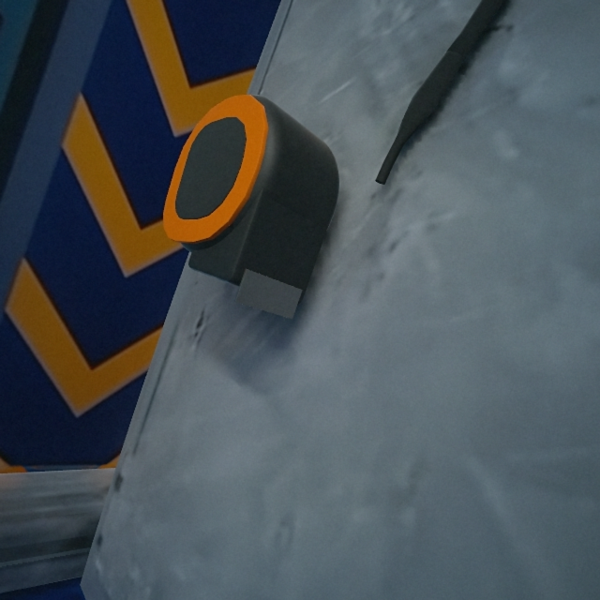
The thin black rod near (427, 99) appears at a camera distance of 5 inches.
Pixel (413, 532) appears at a camera distance of 4 inches.
Pixel (142, 348) appears at a camera distance of 10 inches.
Pixel (455, 281) appears at a camera distance of 4 inches.
Pixel (349, 44) appears at a camera distance of 6 inches.
Pixel (413, 132) appears at a camera distance of 5 inches.
Relative to the camera, pixel (149, 461) sits at a depth of 7 inches.
